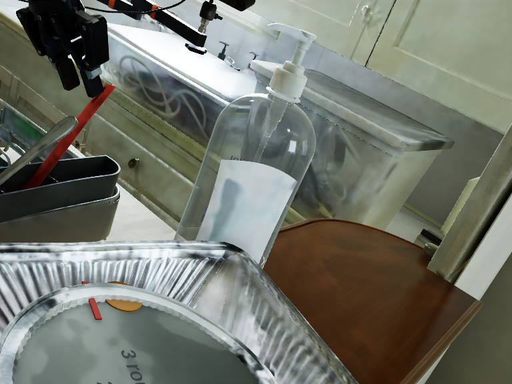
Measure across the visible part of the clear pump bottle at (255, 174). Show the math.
True size ≈ 9.6 cm
Opposite edges: (204, 156), (297, 190)
Size in pixels = √((297 − 204)² + (190 − 156)²) = 99 px
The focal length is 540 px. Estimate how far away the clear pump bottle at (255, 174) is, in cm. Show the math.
Depth = focal length × true size / size in pixels = 540 × 9.6 / 99 = 52.4 cm
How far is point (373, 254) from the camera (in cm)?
77.9
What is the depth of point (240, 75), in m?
1.59
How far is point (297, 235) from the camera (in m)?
0.74
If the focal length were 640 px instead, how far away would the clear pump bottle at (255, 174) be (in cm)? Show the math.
Depth = focal length × true size / size in pixels = 640 × 9.6 / 99 = 62.1 cm
